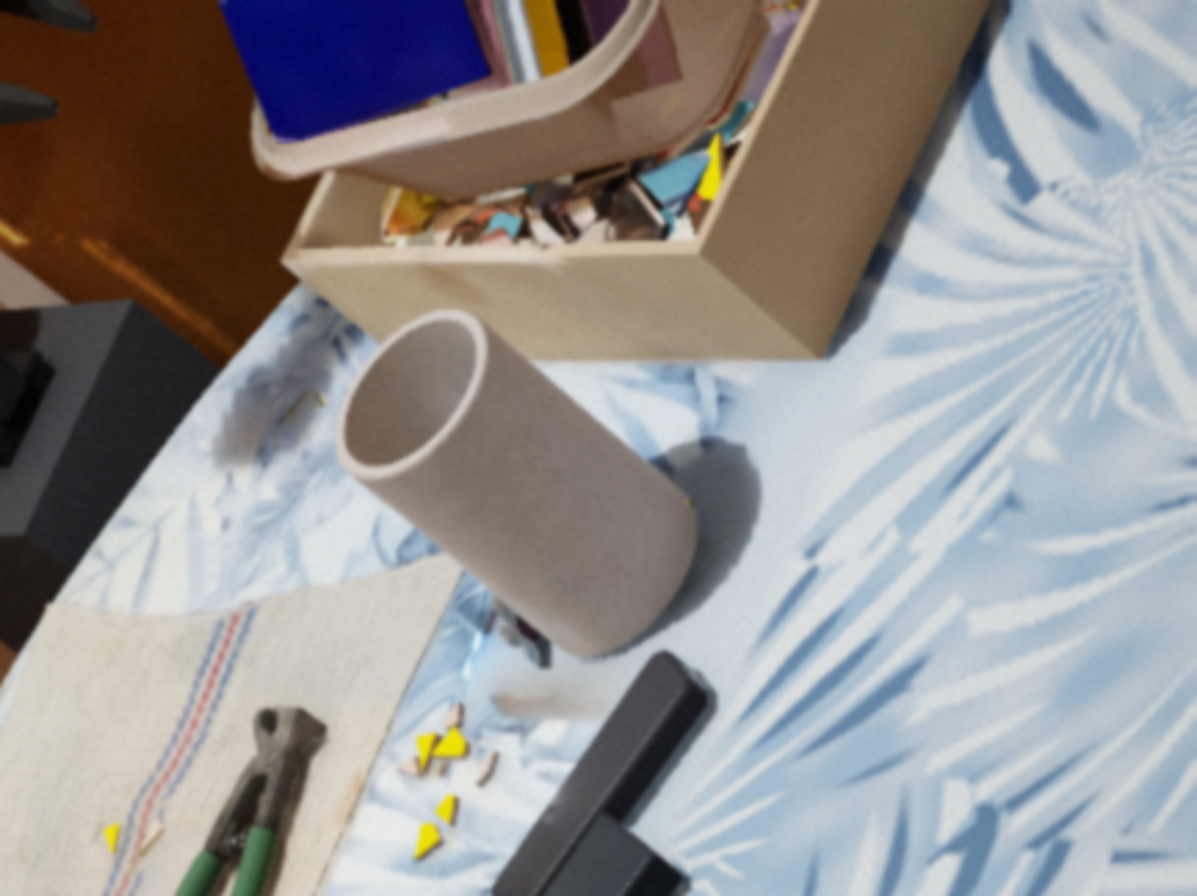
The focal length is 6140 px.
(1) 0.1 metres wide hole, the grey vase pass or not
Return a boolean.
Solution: True
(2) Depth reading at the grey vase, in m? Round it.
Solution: Approx. 2.7 metres.
